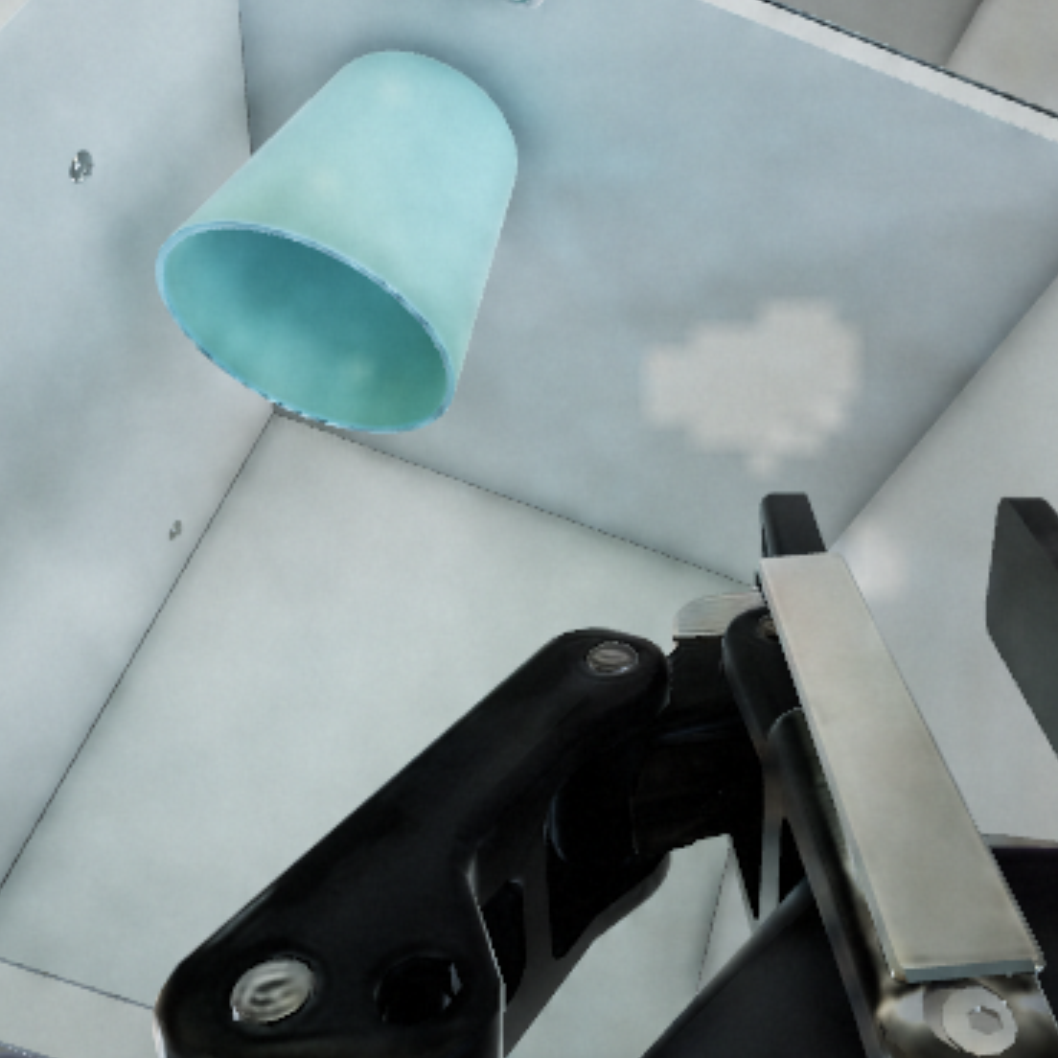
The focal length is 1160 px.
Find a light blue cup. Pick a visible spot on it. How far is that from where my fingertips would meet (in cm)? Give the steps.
Where the fingertips would meet: pixel (901, 554), depth ≈ 17.1 cm
Light blue cup: pixel (398, 217), depth ≈ 27.4 cm
Ahead = object depth − fingertip depth = 27.4 − 17.1 = 10.3 cm
Right of the fingertips ≈ -9.9 cm
Down from the fingertips ≈ -7.0 cm
Total distance = √(ahead² + right² + down²) = √(10.3² + (-9.9)² + (-7.0)²) = 15.9 cm
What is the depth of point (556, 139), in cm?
33.0
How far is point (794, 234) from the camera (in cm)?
33.6
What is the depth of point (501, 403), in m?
0.447
